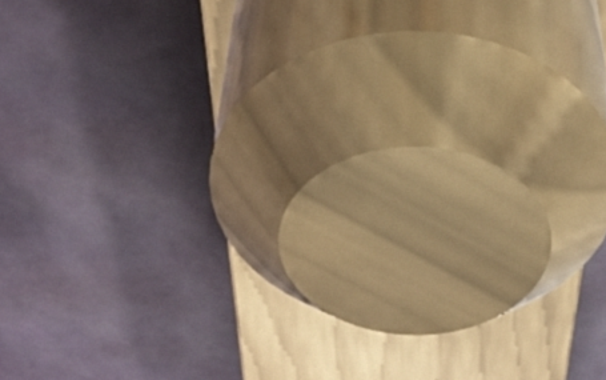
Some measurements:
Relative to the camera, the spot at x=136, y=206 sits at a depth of 14.2 cm.
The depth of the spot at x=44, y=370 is 16.1 cm.
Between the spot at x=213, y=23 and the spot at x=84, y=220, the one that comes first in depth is the spot at x=213, y=23.
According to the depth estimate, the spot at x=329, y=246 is 4.6 cm from the camera.
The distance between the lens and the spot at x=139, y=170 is 13.9 cm.
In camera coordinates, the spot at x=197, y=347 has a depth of 15.7 cm.
